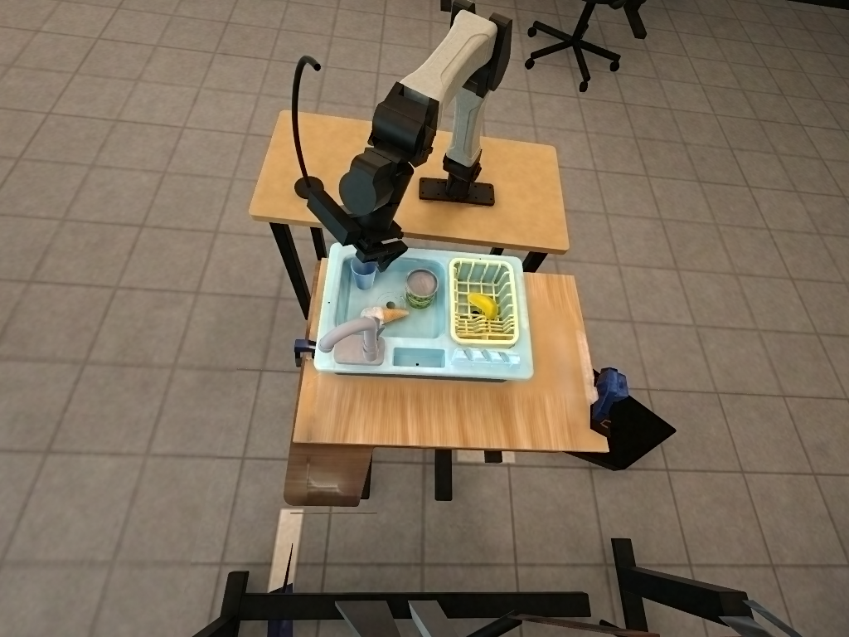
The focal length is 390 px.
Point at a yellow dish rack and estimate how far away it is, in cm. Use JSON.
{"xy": [482, 342], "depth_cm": 71.2}
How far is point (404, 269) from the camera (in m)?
0.823
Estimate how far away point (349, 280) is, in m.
0.807
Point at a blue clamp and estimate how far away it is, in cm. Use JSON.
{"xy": [611, 391], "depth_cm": 72.0}
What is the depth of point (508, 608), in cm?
117.3
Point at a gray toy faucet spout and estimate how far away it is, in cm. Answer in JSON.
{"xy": [347, 328], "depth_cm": 52.9}
